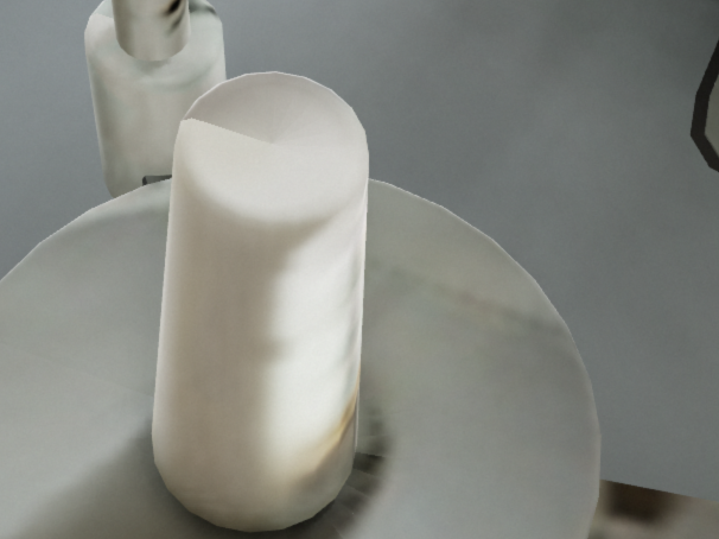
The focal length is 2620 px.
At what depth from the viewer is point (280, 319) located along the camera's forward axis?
0.399 meters

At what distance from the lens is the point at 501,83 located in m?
0.649

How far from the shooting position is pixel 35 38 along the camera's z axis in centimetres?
65.7

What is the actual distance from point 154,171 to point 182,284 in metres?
0.101

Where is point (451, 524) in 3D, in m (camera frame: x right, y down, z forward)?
(0.016, 0.044, 0.457)

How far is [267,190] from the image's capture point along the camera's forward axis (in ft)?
1.249

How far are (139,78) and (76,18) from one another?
18.5 centimetres

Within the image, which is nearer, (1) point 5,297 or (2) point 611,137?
(1) point 5,297

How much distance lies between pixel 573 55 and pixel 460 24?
30 millimetres

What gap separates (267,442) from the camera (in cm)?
42.9

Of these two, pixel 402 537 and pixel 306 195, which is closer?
pixel 306 195

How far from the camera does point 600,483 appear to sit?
46.5cm

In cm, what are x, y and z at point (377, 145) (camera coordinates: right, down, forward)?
(0.4, -3.0, 63.9)

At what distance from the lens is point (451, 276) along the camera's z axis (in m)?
0.486

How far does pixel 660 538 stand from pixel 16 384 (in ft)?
0.389

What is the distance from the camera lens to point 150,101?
1.583 feet

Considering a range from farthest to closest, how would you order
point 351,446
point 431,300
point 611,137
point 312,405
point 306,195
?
1. point 611,137
2. point 431,300
3. point 351,446
4. point 312,405
5. point 306,195
